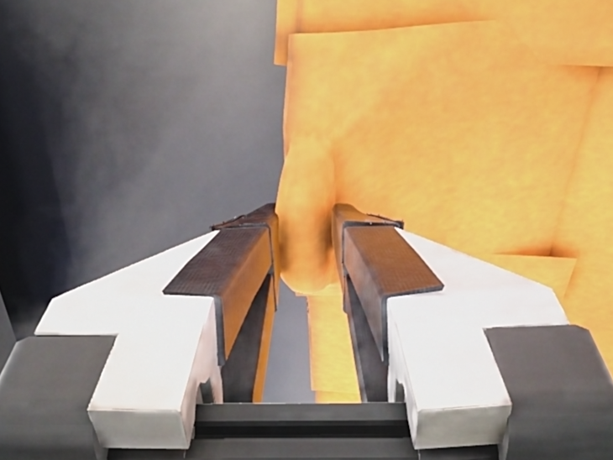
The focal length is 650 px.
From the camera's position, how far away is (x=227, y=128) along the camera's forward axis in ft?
0.77

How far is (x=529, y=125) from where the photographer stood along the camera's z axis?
181mm

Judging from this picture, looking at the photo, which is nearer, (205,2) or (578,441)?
(578,441)

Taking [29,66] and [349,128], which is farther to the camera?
[29,66]

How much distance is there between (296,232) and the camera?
0.503 ft

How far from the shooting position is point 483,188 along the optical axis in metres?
0.19

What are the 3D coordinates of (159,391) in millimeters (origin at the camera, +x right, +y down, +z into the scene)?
(-18, 20, 81)

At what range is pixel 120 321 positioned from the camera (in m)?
0.09

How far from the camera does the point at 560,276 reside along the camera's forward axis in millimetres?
208

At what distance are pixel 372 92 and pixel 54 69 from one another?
0.14 m

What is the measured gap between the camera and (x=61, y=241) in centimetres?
29.4

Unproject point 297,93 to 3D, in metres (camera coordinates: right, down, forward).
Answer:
(-0.002, -0.034, 0.160)

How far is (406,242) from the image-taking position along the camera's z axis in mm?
125

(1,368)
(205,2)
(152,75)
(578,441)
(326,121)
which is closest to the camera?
(578,441)

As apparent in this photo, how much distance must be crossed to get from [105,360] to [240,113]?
0.503 feet

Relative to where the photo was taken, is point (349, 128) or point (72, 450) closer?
point (72, 450)

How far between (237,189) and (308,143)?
9.4 cm

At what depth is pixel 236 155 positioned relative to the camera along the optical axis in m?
0.24

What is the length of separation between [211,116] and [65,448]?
167 mm

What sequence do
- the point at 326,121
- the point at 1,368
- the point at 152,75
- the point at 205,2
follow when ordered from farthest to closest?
the point at 1,368 → the point at 152,75 → the point at 205,2 → the point at 326,121

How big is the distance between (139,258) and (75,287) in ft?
0.15

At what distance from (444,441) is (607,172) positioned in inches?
5.38

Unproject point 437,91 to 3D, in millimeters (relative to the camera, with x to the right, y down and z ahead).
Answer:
(35, -36, 170)
